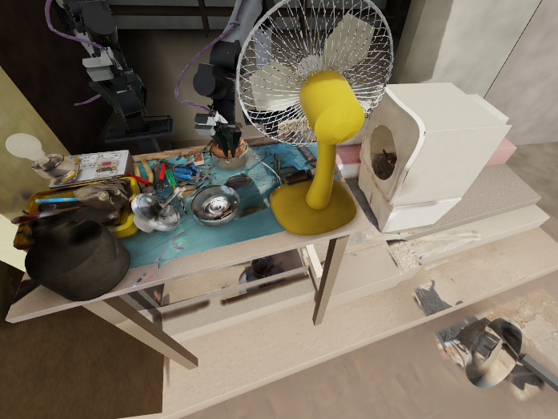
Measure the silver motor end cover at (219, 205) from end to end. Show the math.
True size ≈ 13.9 cm
Edges: (191, 205), (239, 205)
Size in the image = 239 − 191 = 48 px
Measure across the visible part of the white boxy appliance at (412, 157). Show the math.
True size ≈ 90.3 cm
Edges: (374, 213), (460, 89)
Size in the image = √((460 − 374)² + (213 − 89)²) = 151 px
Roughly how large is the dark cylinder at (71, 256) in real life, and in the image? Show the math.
True size ≈ 17.6 cm
Edges: (47, 231), (107, 292)
Size in the image = √((107 − 47)² + (292 − 231)²) = 86 px
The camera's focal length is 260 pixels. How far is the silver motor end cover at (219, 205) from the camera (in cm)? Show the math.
Depth = focal length × true size ÷ size in the image = 260 × 13.9 ÷ 48 = 75.3 cm
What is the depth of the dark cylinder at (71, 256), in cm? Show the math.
Depth = focal length × true size ÷ size in the image = 260 × 17.6 ÷ 86 = 53.2 cm
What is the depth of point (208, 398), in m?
1.280
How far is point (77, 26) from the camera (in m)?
0.597
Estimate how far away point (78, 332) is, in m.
0.742
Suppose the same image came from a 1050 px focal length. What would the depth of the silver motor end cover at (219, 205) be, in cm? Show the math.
Depth = focal length × true size ÷ size in the image = 1050 × 13.9 ÷ 48 = 304.1 cm
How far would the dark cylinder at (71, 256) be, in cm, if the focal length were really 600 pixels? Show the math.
Depth = focal length × true size ÷ size in the image = 600 × 17.6 ÷ 86 = 122.8 cm
